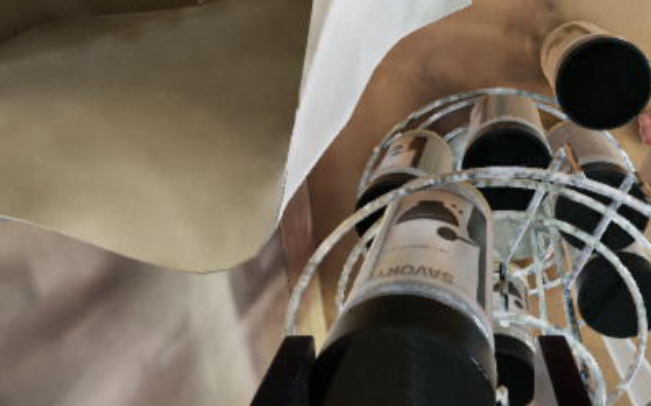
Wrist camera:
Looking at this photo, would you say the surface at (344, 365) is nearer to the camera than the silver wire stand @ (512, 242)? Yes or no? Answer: Yes.
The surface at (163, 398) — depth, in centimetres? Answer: 26.1
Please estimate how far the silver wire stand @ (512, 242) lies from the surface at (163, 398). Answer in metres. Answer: 0.171
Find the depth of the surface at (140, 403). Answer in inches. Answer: 9.8
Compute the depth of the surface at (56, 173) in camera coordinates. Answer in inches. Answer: 3.3
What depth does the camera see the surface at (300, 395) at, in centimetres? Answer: 12.4
